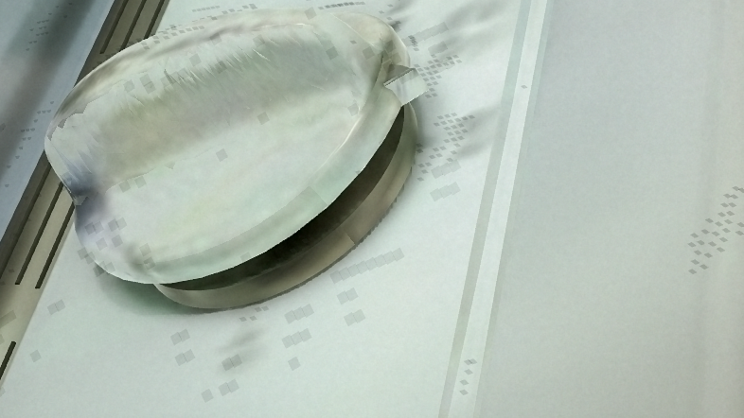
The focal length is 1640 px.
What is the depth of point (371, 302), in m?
0.23
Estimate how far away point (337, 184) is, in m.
0.23
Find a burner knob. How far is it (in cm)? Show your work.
Position in the image: (274, 158)
Endpoints: (194, 20), (298, 284)
Span in the image = √((298 - 194)² + (284 - 20)²) = 284 px
True span ≈ 4.1 cm
Distance = focal length · true span / span in the image = 1640 · 4.1 / 284 = 23.7 cm
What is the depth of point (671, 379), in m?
0.18
